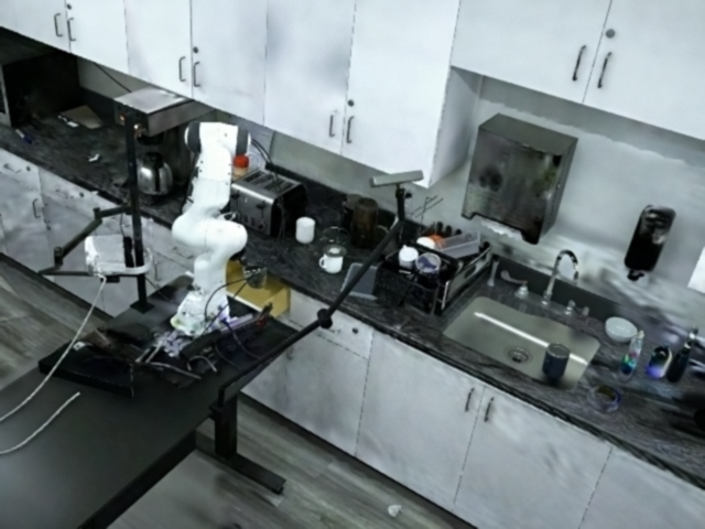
For the log: distance between the spray bottle at (681,365) and the base cabinet door at (533,481)?
A. 4.7 feet B. 2.2 feet
Answer:
B
Let me check the distance from the surface at (243,344) to the surface at (292,423).
A. 3.2 feet B. 1.7 feet
Answer:
A
What depth does the camera see the base cabinet door at (533,481) at?
A. 14.0 feet B. 5.8 feet C. 3.8 feet D. 9.0 feet
Answer:
D
What distance is the surface at (243,344) from the camera at?
A. 13.7 feet B. 3.7 feet C. 8.9 feet D. 5.7 feet
Answer:
C
How far does the camera sit from the spray bottle at (681,365)?
A. 8.7 feet B. 32.8 feet C. 13.6 feet D. 21.1 feet
Answer:
A
